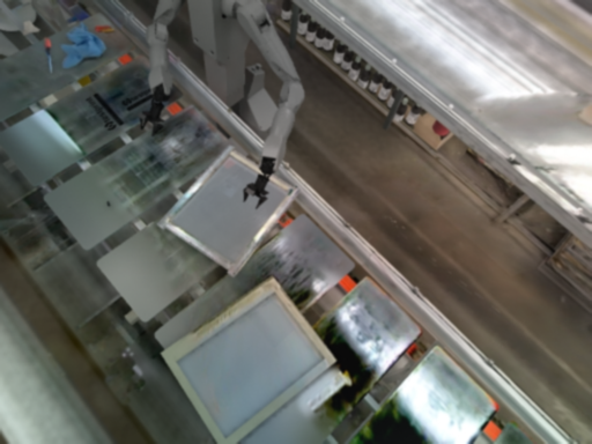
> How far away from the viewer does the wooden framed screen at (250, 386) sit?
6.4 ft
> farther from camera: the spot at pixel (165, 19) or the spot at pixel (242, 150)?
The spot at pixel (242, 150)
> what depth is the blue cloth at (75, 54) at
8.5 ft
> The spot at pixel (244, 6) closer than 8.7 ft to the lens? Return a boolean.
True
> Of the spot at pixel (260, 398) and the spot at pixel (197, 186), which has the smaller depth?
The spot at pixel (260, 398)
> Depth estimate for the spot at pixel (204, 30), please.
7.4 ft
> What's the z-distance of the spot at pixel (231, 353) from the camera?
6.6 ft
